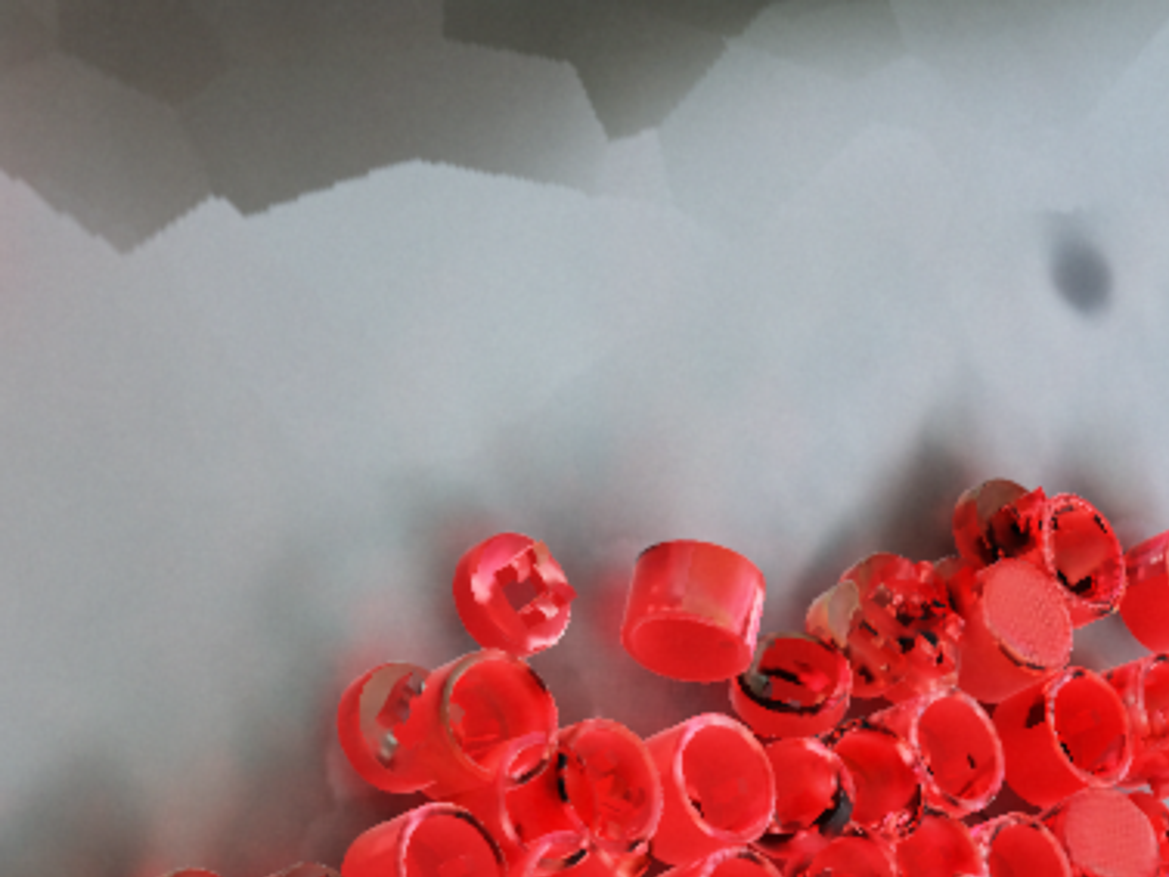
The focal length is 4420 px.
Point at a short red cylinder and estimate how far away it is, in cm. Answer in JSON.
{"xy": [503, 559], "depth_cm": 46.5}
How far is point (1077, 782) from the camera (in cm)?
50.9
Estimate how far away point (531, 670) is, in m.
0.45
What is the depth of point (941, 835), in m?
0.49
